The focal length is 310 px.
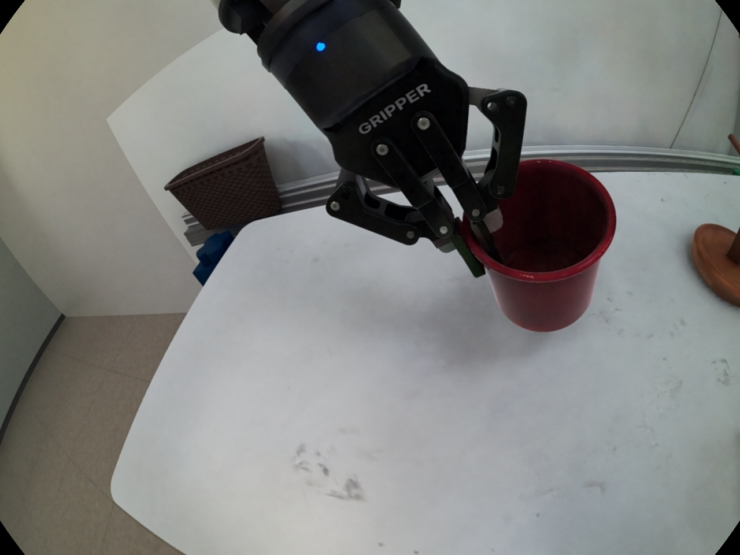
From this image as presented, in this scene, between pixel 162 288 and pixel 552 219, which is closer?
pixel 552 219

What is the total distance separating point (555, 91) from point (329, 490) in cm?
81.9

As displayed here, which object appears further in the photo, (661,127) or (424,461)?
(661,127)

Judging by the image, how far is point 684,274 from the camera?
0.24 metres

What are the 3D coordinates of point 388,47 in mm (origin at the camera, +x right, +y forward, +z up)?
(8, 104, 97)

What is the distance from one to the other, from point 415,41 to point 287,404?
32.3 cm

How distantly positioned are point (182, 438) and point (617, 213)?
674 mm

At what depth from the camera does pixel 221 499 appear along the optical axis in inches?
8.81

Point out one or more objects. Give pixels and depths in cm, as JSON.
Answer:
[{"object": "basket", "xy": [232, 200], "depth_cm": 73.7}]

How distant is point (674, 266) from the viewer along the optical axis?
0.25 metres

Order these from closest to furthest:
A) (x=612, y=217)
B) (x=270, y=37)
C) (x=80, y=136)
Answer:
(x=270, y=37) → (x=612, y=217) → (x=80, y=136)

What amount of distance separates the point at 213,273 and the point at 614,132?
3.240 ft

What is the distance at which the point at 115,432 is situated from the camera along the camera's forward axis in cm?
93.0

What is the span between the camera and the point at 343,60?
0.344ft

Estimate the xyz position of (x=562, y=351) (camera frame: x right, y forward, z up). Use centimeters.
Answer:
(18.5, 24.8, -7.2)

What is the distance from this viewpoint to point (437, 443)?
8.97 inches

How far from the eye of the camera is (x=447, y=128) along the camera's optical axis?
137mm

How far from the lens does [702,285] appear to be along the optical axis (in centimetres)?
21.8
